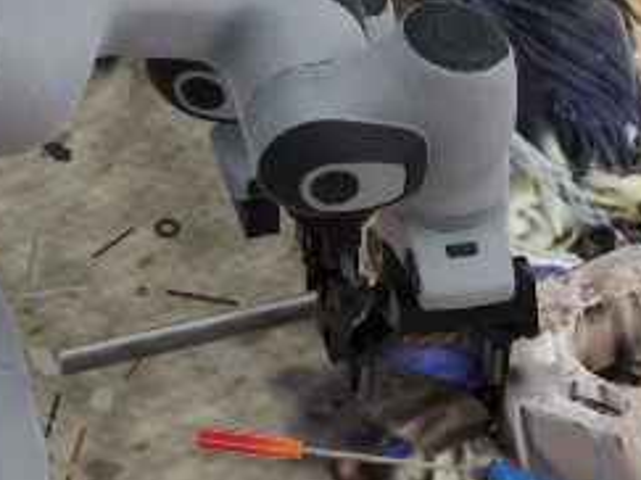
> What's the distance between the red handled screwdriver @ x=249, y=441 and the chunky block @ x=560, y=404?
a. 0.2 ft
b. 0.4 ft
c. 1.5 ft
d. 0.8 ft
d
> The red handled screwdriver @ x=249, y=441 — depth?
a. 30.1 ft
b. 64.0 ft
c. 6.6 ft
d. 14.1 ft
d
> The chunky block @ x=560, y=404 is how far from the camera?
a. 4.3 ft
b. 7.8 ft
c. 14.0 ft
c
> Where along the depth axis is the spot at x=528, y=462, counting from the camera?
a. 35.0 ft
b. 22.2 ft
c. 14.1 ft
c
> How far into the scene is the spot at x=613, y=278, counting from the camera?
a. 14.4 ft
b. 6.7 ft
a
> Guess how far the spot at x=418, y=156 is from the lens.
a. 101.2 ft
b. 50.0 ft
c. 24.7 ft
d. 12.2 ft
d
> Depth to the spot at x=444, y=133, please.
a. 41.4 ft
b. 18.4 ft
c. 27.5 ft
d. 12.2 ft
d
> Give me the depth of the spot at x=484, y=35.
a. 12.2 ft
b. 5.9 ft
a
